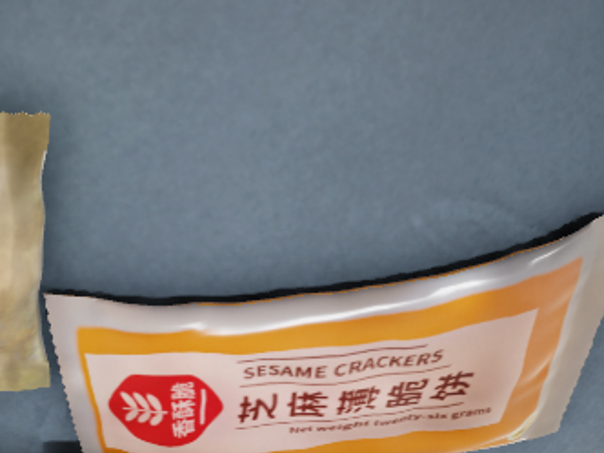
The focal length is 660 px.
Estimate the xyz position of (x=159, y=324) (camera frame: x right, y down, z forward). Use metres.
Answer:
(-0.032, 0.023, 0.145)

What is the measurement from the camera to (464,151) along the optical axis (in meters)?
0.157

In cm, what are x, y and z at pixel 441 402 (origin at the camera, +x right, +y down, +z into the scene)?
(3.9, 4.8, 17.5)

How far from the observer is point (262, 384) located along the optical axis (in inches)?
6.19

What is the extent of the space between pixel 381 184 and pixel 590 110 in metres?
0.059

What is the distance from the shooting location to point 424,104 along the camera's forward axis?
0.149 metres

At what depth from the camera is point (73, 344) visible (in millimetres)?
148

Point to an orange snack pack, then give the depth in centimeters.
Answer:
(377, 410), 17.1 centimeters

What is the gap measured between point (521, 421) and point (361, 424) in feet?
0.170

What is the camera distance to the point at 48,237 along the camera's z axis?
14.7cm

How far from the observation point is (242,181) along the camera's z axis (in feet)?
0.489

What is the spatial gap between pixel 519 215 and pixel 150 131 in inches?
3.83

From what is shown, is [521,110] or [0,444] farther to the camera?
[0,444]

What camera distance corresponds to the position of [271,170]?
0.489 feet

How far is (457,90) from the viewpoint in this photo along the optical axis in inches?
5.84

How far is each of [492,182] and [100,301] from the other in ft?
0.325

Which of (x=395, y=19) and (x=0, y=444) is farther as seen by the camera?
(x=0, y=444)
